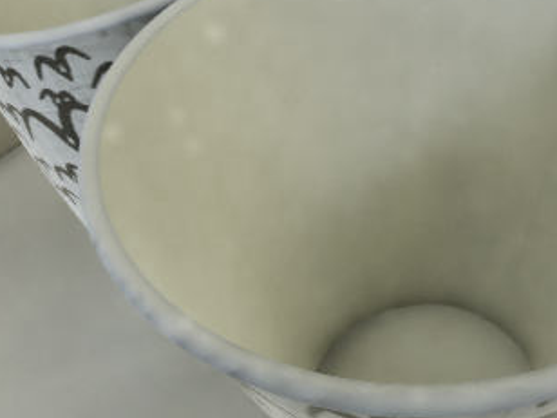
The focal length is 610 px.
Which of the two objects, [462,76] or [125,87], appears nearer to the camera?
[125,87]

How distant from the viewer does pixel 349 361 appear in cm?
16.1

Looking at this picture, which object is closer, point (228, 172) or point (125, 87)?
point (125, 87)

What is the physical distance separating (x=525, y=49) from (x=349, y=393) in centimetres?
8.3

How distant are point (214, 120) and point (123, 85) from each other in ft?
0.08

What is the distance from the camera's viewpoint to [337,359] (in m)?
0.16

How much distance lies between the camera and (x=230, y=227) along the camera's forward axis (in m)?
0.12

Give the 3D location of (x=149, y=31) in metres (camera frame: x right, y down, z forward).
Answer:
(-0.020, -0.026, 0.089)

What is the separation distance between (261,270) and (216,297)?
23 mm

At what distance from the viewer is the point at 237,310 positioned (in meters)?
0.12

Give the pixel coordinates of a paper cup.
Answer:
(554, 189)

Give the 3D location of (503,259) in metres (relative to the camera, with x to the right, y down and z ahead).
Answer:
(0.054, 0.013, 0.142)

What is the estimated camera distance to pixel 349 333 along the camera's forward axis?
16.6 cm

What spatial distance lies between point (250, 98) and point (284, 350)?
6.1 cm

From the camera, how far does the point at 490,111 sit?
0.389 feet

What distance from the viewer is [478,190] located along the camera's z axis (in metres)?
0.13

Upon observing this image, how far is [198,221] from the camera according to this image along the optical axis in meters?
0.10

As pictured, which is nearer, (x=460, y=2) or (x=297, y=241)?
(x=460, y=2)
